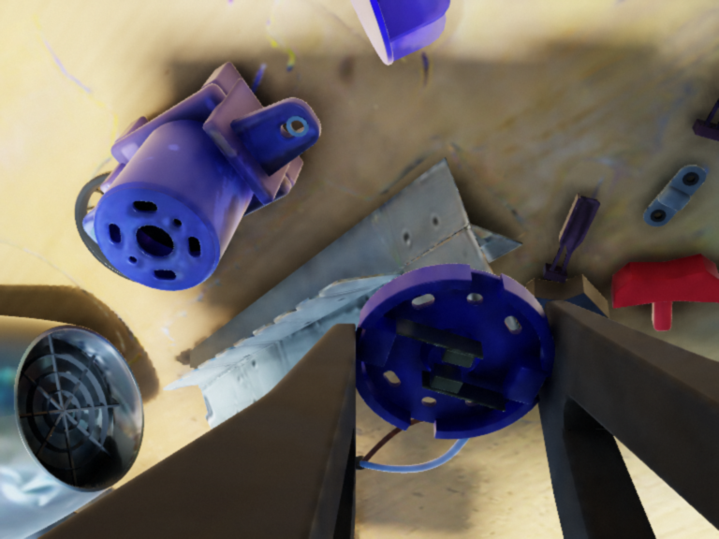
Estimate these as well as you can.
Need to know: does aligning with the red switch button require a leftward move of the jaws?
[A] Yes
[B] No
B
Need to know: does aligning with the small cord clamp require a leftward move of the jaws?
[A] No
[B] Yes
A
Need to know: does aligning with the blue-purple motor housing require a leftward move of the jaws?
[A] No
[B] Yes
B
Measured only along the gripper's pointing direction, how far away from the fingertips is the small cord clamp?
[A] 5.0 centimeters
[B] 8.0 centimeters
B
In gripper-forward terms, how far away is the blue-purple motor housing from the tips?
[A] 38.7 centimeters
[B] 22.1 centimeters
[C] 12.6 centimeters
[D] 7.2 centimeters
D
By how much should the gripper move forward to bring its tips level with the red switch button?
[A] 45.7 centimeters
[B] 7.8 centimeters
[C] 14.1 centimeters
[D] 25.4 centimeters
B
